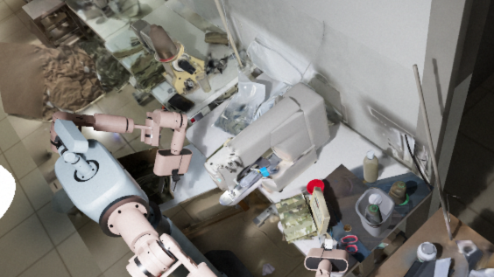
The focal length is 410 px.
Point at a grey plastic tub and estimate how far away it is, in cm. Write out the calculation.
Location: (380, 227)
Edges: (361, 196), (389, 224)
Span in the image = sqrt((389 - 361)^2 + (224 - 196)^2) = 40 px
Actual span: about 16.1 cm
Depth = focal length * actual span / span in the image = 410 * 16.1 / 40 = 165.0 cm
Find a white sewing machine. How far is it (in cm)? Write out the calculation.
Location: (285, 147)
Edges: (219, 201), (324, 103)
Span in the image = sqrt((324 - 219)^2 + (201 - 103)^2) = 144 px
Actual span: about 61.2 cm
Depth = focal length * actual span / span in the image = 410 * 61.2 / 144 = 174.2 cm
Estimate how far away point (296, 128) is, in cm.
168.3
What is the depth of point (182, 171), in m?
1.711
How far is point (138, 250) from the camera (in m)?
1.247
